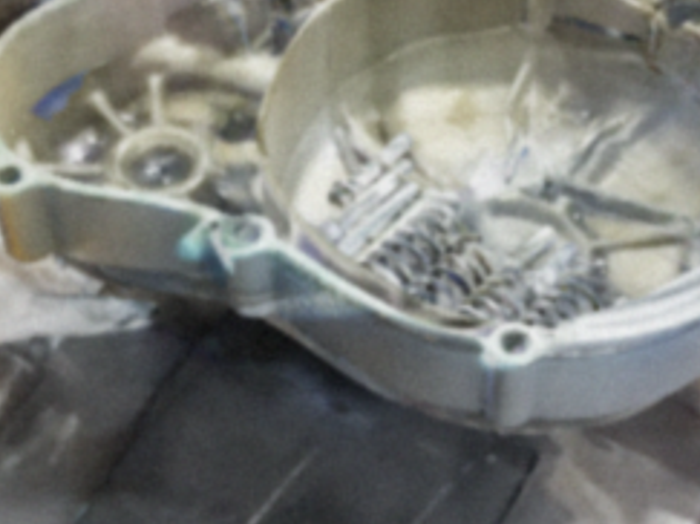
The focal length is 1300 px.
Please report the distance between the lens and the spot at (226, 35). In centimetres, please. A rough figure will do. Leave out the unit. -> 38
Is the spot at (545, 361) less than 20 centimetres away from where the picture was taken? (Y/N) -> N
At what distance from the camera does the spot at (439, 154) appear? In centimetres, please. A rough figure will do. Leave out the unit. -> 40
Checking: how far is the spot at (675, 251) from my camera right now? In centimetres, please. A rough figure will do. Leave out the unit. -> 37
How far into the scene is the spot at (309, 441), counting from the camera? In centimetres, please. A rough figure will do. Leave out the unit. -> 39
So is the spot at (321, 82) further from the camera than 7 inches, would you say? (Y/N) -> Y
